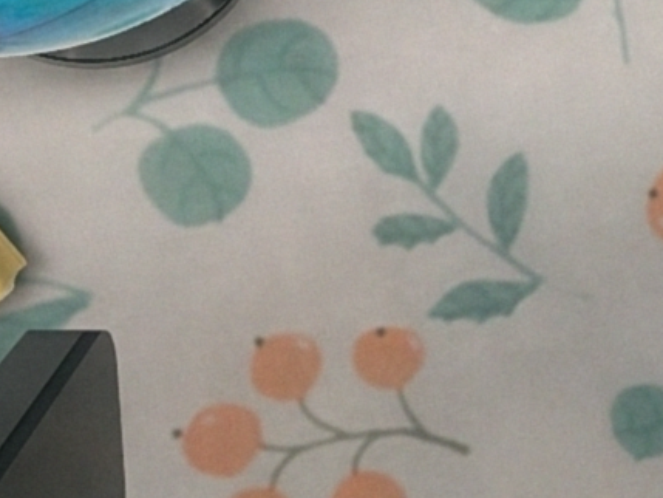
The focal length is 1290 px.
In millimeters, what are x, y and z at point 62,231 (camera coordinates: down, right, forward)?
(-5, -76, 371)

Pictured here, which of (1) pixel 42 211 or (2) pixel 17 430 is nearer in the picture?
(2) pixel 17 430

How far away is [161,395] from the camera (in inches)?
14.65

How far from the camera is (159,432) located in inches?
14.66

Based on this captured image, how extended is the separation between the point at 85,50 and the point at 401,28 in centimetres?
9.0

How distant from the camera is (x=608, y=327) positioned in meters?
0.38

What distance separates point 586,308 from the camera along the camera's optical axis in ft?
1.24

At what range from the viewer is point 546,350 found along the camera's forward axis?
376mm

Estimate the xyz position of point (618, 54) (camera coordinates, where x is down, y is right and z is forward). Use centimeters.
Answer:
(-5.8, 8.5, 37.7)

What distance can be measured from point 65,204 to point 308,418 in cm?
9.2

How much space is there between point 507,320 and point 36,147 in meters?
0.14

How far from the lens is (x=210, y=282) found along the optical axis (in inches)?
14.67

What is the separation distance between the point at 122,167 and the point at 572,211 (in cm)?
13.1

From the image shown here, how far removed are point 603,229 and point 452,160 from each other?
0.05 metres

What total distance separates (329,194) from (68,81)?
8.1 centimetres

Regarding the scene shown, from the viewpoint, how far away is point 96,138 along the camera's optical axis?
371 mm

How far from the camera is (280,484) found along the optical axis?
374 mm

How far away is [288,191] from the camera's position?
14.69 inches

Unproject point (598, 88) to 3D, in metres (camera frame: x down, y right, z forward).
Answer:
(-0.047, 0.079, 0.376)
